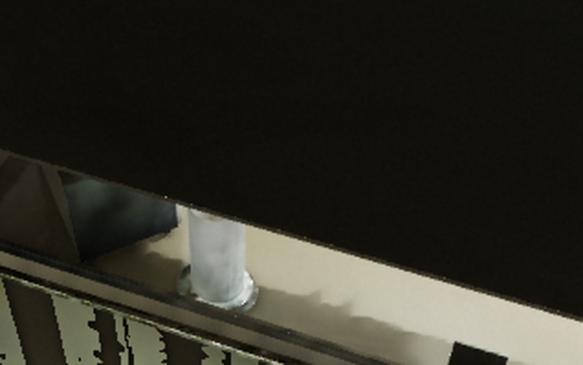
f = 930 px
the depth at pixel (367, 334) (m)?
I'd say 2.1 m.
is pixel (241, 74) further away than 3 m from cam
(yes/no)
no
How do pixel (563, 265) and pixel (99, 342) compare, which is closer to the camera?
The nearer one is pixel (563, 265).
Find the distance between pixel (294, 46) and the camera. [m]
It's roughly 1.4 m from the lens.
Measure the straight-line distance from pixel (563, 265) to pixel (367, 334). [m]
My estimate is 0.7 m.
